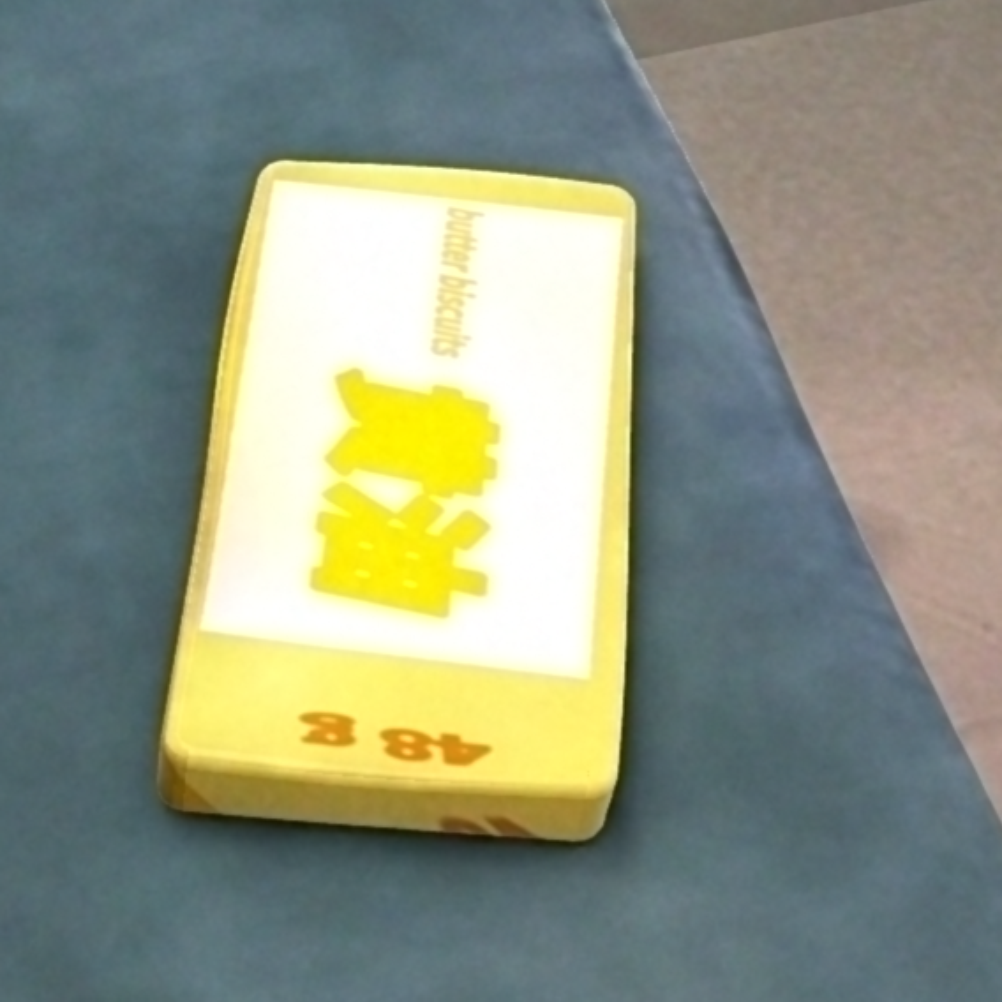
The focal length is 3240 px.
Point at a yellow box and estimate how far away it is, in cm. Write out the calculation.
Position in the image: (394, 478)
Opposite edges: (204, 481), (627, 514)
Size in the image = sqrt((627 - 204)^2 + (514 - 481)^2) = 424 px
True size ≈ 7.7 cm
Depth = focal length * true size / size in the image = 3240 * 7.7 / 424 = 58.8 cm
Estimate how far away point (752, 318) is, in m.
0.66
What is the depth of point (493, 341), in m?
0.62
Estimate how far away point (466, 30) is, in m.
0.70
